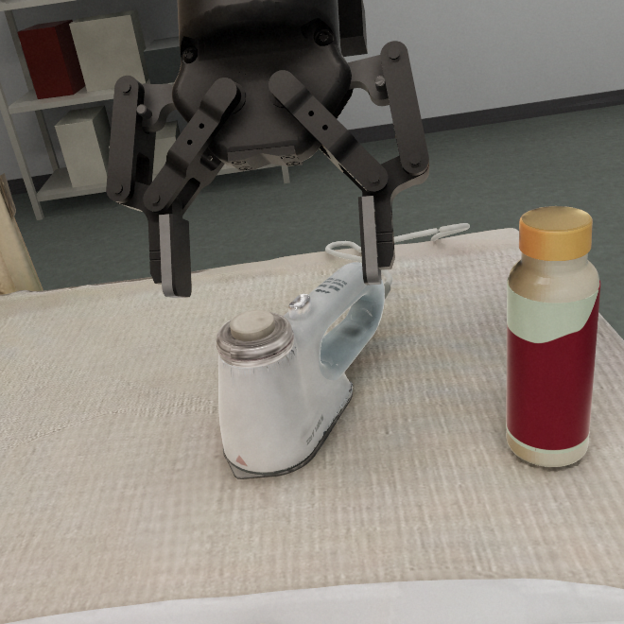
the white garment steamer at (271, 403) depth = 0.472 m.
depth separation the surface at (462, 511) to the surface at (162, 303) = 0.301 m.
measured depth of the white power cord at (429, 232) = 0.688 m.
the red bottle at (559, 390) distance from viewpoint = 0.435 m.
